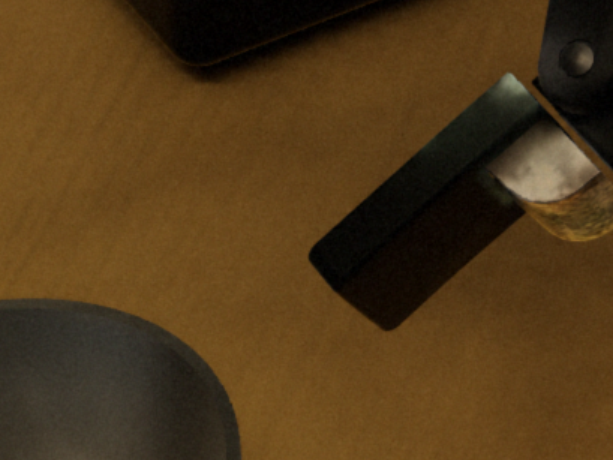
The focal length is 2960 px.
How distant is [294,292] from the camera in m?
0.554

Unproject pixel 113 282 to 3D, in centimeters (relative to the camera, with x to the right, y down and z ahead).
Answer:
(-3.6, 1.0, 55.3)

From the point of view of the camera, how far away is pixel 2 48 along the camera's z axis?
0.594 metres

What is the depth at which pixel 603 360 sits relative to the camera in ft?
1.791

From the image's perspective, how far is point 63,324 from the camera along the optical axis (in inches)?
18.48

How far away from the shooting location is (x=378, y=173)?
1.890 ft

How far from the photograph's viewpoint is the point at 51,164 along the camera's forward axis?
573 mm

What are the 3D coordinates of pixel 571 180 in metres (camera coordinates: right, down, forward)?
(0.035, -0.006, 0.386)

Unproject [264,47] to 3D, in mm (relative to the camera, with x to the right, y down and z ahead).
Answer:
(-9, -37, 599)

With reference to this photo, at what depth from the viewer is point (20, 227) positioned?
1.842 feet

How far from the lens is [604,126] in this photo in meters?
0.386

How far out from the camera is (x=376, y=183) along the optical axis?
22.60 inches
